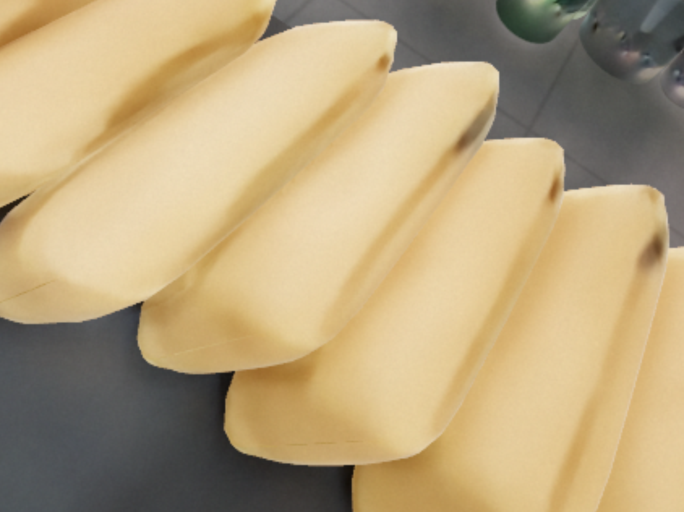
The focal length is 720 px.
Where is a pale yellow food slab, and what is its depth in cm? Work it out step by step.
Pixel: (482, 232)
Edge pixels: (275, 461), (563, 193)
Span in the image = sqrt((563 - 275)^2 + (461 - 193)^2) = 393 px
True span ≈ 10.1 cm
Distance from the camera = focal length * true span / span in the image = 720 * 10.1 / 393 = 18.5 cm
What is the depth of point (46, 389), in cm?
16.9
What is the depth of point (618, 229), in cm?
19.7
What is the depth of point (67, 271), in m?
0.134
